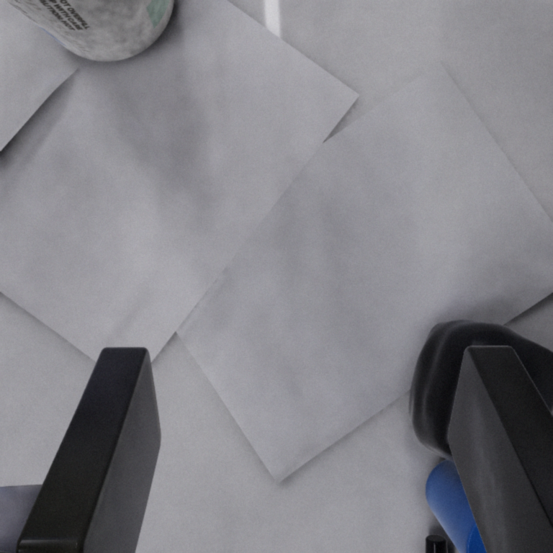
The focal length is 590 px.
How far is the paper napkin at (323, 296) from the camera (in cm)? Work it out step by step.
Physical size ≈ 16.5 cm
Edges: (207, 377), (512, 165)
Size in pixels = √((512 − 207)² + (377 − 165)²) = 371 px
Distance = focal length × physical size / size in pixels = 590 × 16.5 / 371 = 26.2 cm
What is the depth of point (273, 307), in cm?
26.1
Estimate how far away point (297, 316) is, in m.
0.26
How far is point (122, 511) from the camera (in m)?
0.08
